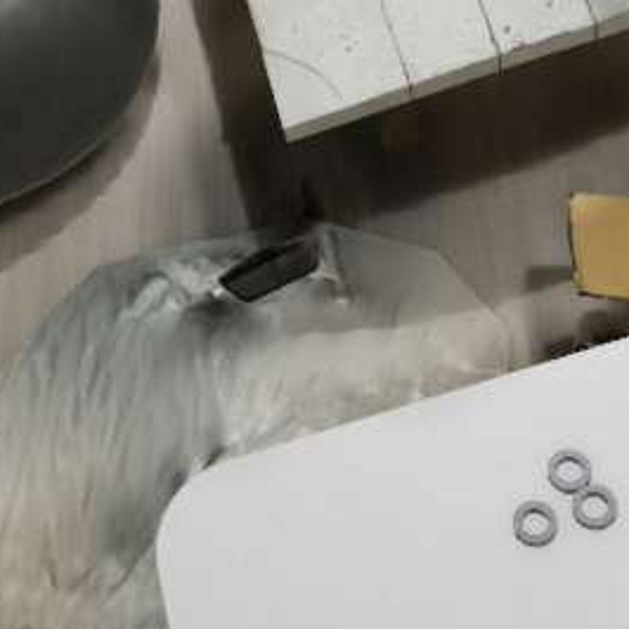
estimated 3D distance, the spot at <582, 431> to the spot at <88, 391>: 17.9 inches
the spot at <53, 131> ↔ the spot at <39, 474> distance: 11.9 inches
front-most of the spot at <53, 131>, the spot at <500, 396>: the spot at <500, 396>
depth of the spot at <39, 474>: 41.5 inches
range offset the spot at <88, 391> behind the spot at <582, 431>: 11.1 inches
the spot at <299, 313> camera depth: 42.5 inches
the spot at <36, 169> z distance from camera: 45.0 inches
